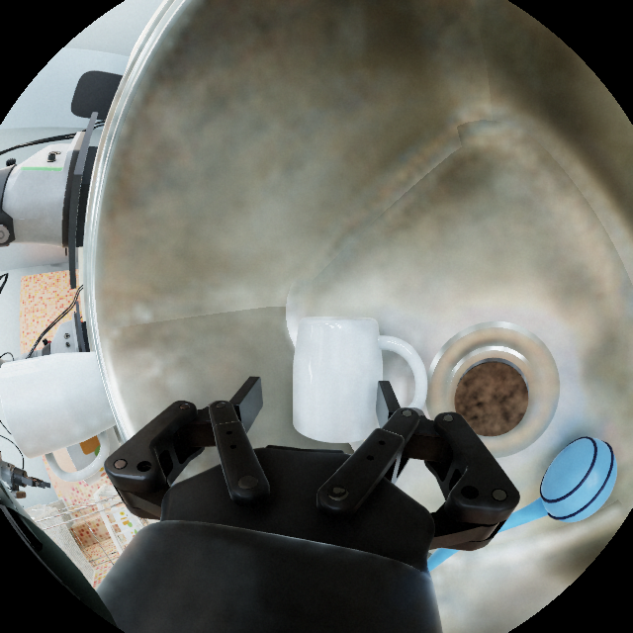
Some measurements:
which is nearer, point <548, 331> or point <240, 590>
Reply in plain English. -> Point <240, 590> is in front.
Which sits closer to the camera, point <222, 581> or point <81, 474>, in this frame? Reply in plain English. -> Pretty sure it's point <222, 581>.
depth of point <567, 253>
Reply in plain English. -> Close to 0.101 metres.
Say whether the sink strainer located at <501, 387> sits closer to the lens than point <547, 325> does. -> No
